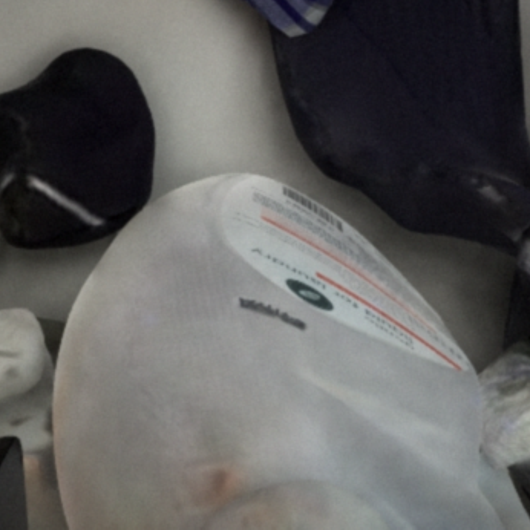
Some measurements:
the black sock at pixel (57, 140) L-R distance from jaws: 9.2 cm left.
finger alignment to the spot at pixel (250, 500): 1.2 cm left and 4.9 cm down.
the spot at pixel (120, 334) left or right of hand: Left.
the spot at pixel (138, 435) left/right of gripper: Left.
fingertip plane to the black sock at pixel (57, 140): 28.7 cm.
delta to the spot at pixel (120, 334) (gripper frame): 5.0 cm left, 2.5 cm down and 14.4 cm forward.
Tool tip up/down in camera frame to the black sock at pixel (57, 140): Up.
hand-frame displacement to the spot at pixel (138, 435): 4.2 cm left, 4.5 cm down and 11.7 cm forward.
